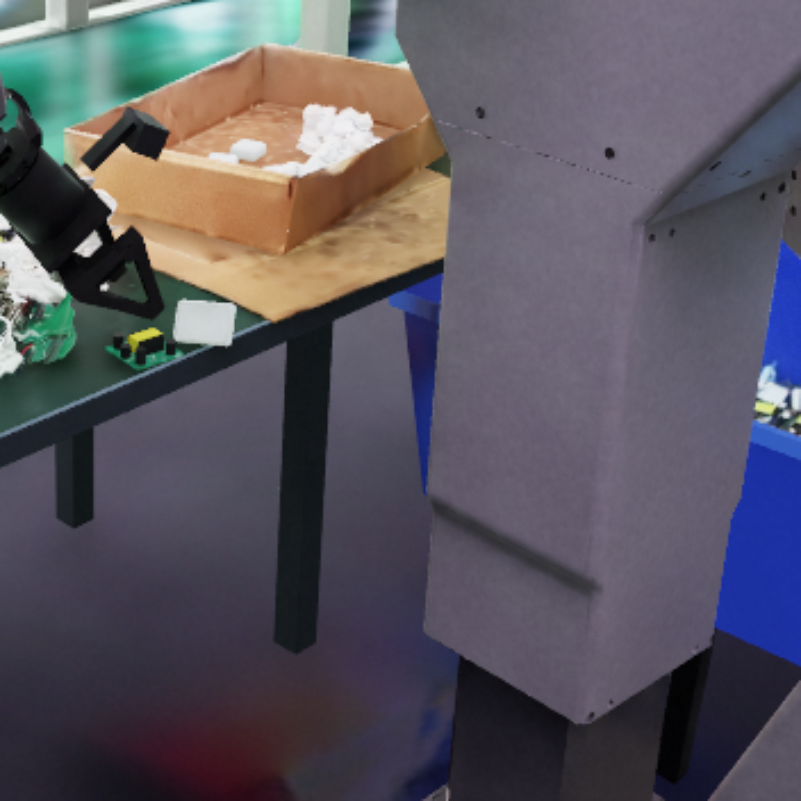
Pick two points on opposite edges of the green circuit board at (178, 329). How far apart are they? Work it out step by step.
Actual size ≈ 10.3 cm
Endpoints: (108, 350), (233, 314)
Size in pixels = √((233 − 108)² + (350 − 314)²) = 130 px
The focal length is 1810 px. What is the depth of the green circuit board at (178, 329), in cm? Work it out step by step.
Distance from the camera = focal length × actual size / size in pixels = 1810 × 10.3 / 130 = 143.4 cm
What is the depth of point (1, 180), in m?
1.30
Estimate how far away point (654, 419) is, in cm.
122.0
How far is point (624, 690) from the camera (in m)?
1.31
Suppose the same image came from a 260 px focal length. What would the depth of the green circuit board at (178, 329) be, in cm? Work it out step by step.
Distance from the camera = focal length × actual size / size in pixels = 260 × 10.3 / 130 = 20.6 cm
